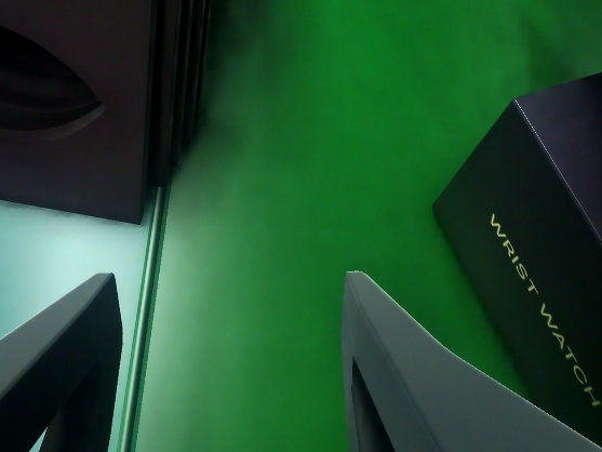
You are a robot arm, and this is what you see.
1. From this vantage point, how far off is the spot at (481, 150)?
21.1cm
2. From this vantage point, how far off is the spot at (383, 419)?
8.3cm
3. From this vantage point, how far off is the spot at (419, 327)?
8.9cm
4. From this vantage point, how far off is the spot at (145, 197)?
23.4cm
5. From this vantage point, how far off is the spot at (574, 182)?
18.2cm
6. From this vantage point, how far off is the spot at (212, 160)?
24.5cm
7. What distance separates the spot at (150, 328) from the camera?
21.7cm
